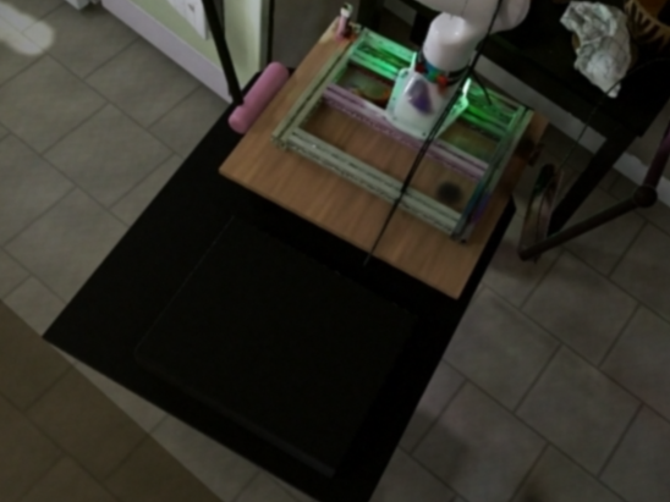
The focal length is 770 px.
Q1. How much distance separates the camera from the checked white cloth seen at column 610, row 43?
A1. 194 cm

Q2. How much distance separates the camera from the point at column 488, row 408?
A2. 235 cm

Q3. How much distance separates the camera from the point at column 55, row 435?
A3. 219 cm

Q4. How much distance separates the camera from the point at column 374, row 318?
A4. 169 cm

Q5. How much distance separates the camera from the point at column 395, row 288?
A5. 183 cm

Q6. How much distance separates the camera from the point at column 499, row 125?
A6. 186 cm

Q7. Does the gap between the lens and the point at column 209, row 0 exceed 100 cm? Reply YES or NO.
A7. YES

